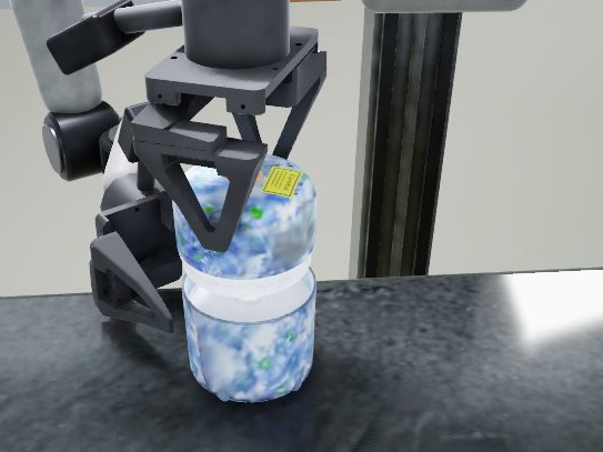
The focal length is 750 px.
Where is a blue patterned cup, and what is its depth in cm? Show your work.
Position in the image: (252, 353)
Endpoints: (187, 338), (314, 332)
Size in the image = √((314 - 187)² + (338 - 332)²) = 127 px
Actual size ≈ 8.3 cm
Distance from the camera = focal length × actual size / size in the image = 750 × 8.3 / 127 = 49.0 cm
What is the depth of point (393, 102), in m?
0.92
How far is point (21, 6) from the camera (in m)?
0.63
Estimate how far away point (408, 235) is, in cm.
102.2
